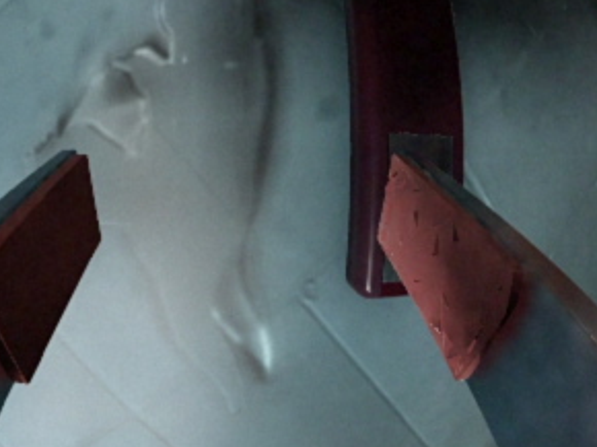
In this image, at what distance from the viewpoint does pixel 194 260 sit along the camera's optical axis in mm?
142

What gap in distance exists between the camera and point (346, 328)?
0.159 meters

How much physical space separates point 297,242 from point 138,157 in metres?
0.071

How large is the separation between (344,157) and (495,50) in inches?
3.95

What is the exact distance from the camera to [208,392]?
152mm

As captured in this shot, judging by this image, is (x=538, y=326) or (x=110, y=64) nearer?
(x=538, y=326)

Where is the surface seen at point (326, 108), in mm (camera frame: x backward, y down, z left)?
(-143, -45, -12)

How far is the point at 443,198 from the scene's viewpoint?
0.193 ft

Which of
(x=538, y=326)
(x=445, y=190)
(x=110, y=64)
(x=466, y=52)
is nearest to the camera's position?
(x=538, y=326)

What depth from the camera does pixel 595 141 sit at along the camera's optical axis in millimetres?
178

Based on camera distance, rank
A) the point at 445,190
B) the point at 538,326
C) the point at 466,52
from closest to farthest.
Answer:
the point at 538,326, the point at 445,190, the point at 466,52

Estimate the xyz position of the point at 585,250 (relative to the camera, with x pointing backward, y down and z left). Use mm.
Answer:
(-186, 20, -181)

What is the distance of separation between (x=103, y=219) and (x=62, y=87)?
0.190ft

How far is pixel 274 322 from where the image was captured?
0.152 metres

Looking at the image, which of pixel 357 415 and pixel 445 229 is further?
pixel 357 415

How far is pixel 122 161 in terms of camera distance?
0.131m

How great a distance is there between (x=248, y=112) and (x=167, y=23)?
0.049 meters

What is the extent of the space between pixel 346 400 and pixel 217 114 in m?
0.141

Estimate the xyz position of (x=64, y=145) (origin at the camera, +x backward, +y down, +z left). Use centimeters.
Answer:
(-12.5, -3.1, 9.2)

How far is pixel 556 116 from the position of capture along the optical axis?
0.168m

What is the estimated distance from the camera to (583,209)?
0.181m

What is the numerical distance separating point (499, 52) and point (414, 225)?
146 millimetres
